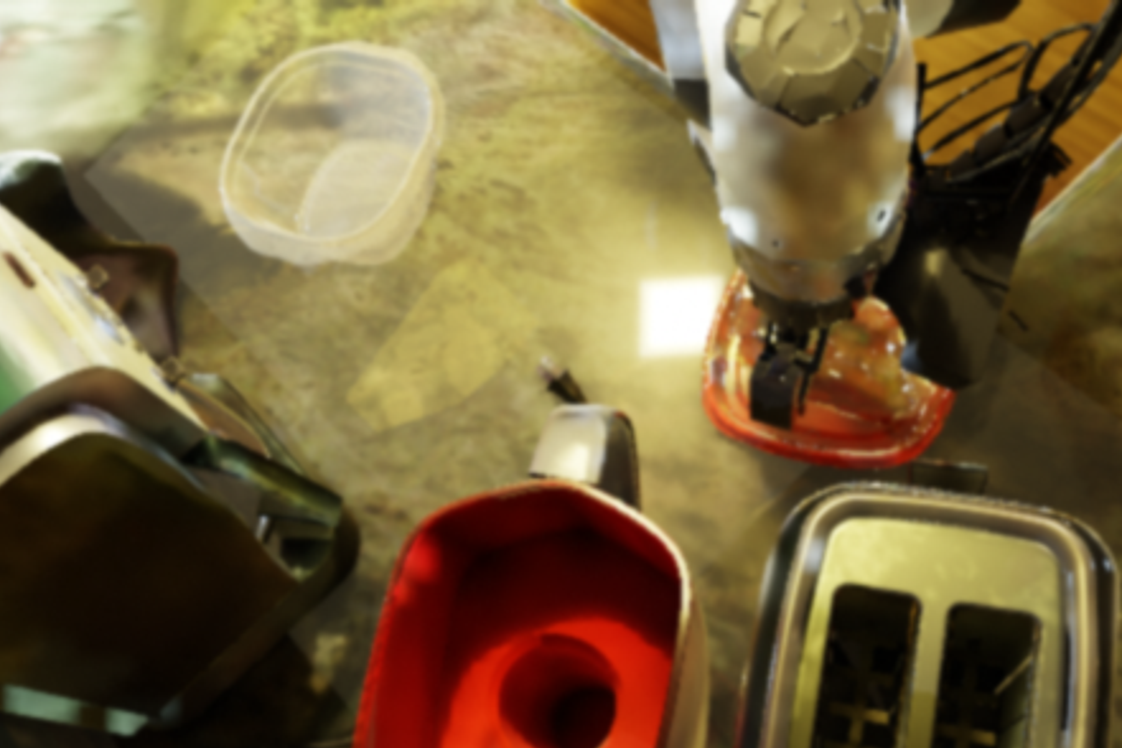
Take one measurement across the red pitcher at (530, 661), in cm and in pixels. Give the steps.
Physical size ≈ 16.3 cm
Opposite edges: (374, 639), (709, 687)
Apparent size = √((709 - 374)² + (687 - 639)²) = 338 px
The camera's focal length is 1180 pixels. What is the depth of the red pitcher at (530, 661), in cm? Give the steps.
Depth = focal length · physical size / apparent size = 1180 · 16.3 / 338 = 56.9 cm
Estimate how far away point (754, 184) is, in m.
0.528
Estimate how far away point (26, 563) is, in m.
0.599
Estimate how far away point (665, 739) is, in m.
0.498
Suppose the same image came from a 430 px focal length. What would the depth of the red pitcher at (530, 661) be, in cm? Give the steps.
Depth = focal length · physical size / apparent size = 430 · 16.3 / 338 = 20.7 cm
